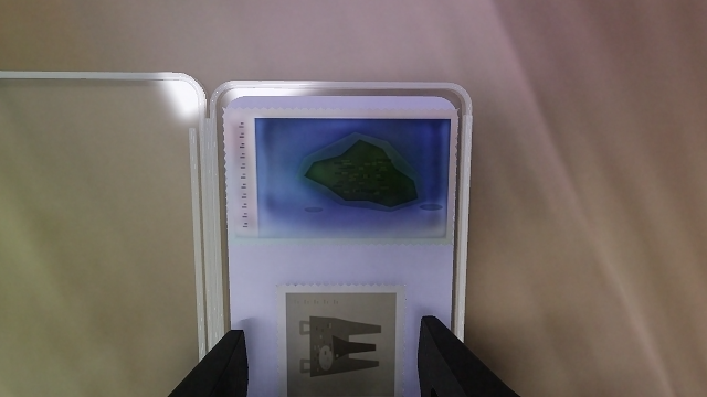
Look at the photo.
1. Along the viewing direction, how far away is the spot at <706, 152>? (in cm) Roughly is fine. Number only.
12
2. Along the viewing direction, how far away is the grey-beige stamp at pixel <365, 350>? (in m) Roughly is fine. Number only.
0.12
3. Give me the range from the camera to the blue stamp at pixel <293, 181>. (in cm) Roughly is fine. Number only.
11
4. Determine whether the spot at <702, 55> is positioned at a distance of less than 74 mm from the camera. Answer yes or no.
no
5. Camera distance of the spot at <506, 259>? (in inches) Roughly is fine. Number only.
5
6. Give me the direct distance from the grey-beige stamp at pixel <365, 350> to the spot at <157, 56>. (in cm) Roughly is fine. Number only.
8
